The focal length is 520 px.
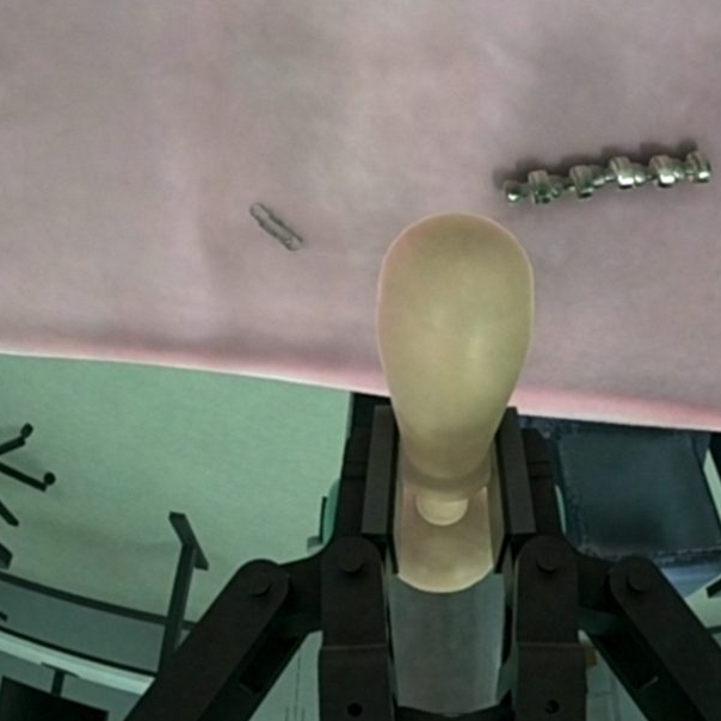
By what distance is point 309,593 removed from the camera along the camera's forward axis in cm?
9.8

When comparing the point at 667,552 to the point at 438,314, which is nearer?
the point at 438,314

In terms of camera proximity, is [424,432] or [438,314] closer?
[438,314]

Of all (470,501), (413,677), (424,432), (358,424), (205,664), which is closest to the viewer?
(205,664)

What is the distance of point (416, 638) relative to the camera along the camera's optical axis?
0.307m

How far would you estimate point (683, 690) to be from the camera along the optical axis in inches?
2.66

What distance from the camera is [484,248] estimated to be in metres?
0.083

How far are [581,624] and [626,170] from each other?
0.153 meters

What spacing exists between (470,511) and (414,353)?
2.94 inches

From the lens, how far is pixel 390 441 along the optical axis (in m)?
0.119

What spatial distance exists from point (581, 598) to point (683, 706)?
31mm

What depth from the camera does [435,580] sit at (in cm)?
14.4

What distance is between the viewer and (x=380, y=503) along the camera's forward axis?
108 mm

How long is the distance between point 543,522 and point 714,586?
0.633 metres

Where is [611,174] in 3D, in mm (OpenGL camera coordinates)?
(91, 70, -168)

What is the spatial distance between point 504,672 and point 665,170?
17.1 centimetres

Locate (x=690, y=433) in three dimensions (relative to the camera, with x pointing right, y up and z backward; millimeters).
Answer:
(382, -87, -516)

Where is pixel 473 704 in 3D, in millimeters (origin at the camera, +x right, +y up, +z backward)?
(66, -223, -280)

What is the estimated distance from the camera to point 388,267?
0.090 metres

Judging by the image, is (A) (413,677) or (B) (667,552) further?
(B) (667,552)

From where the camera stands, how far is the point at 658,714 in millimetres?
77

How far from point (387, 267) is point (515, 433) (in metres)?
0.053

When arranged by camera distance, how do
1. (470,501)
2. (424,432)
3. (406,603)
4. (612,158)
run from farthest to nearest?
(406,603)
(612,158)
(470,501)
(424,432)
